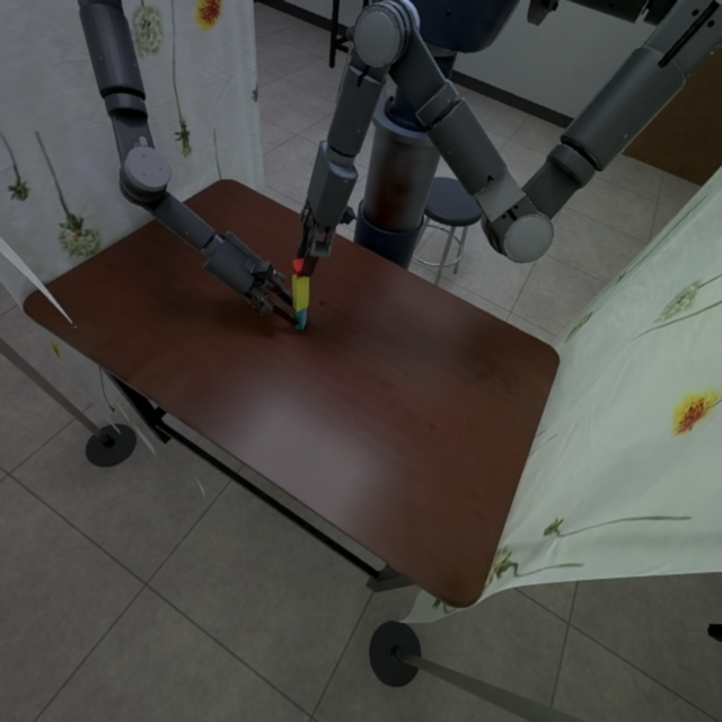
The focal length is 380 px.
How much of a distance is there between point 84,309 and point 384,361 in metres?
0.613

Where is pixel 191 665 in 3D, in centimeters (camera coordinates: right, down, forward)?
(-47.1, 84.4, 105.9)

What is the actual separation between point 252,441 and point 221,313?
29.9 centimetres

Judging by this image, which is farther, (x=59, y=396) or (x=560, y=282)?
(x=560, y=282)

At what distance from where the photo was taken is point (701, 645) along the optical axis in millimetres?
1270

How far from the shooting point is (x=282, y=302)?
2.776 ft

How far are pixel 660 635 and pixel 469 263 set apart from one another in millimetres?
1755

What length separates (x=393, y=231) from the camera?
3.174 ft

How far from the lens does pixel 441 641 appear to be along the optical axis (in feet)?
3.848

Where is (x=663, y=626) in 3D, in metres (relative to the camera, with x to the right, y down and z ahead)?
(1.020, 0.895, 1.285)

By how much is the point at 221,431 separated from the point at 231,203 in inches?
25.17

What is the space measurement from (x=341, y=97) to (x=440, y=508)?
24.54 inches

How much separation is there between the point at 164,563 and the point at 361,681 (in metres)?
0.682

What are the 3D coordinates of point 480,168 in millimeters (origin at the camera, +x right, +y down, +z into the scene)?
(156, -252, 499)

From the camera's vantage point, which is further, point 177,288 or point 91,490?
point 91,490

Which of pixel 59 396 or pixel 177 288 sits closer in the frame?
pixel 177 288

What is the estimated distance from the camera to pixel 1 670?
999 mm

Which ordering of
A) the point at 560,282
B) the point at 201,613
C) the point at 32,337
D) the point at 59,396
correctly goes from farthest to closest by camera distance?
the point at 560,282 → the point at 32,337 → the point at 201,613 → the point at 59,396

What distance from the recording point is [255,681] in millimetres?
1060

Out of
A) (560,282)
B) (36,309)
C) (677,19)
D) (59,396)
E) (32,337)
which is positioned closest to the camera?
(677,19)

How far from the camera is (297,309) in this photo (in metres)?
0.757

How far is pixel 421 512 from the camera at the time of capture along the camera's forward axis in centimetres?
64.3

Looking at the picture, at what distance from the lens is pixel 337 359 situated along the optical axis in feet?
2.580
